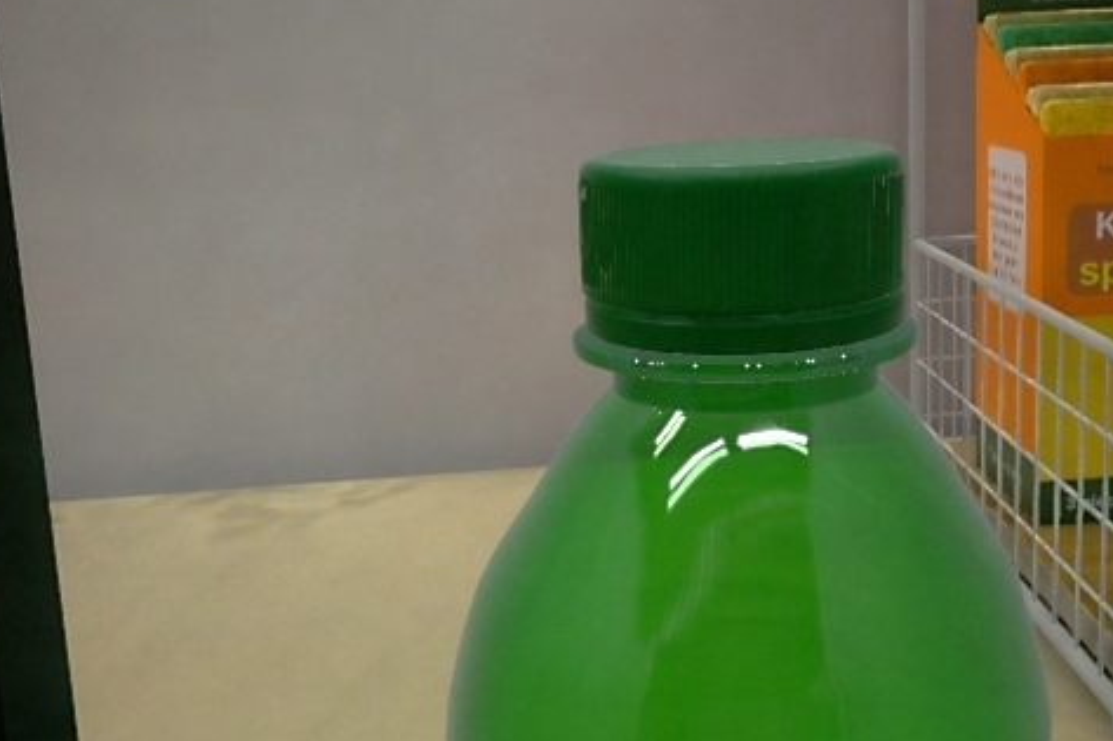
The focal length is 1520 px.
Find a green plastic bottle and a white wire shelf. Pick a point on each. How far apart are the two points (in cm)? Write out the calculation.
Green plastic bottle: pixel (631, 739), depth ≈ 12.6 cm
White wire shelf: pixel (1109, 575), depth ≈ 39.1 cm
Offset in the image plane ≈ 11.5 cm
Depth offset = 39.1 − 12.6 = 26.5 cm
Distance = √(offset in the image plane² + depth offset²) = √(11.5² + 26.5²) = 28.9 cm
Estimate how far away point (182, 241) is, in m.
0.523
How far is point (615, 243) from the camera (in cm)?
13.1
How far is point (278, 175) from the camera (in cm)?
52.2
